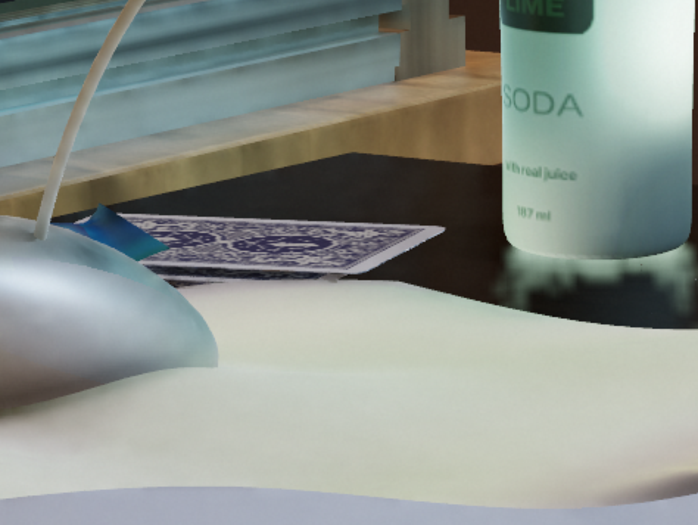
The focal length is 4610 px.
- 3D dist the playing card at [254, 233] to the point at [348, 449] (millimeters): 570
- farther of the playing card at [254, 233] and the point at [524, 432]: playing card at [254, 233]
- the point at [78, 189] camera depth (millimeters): 1377
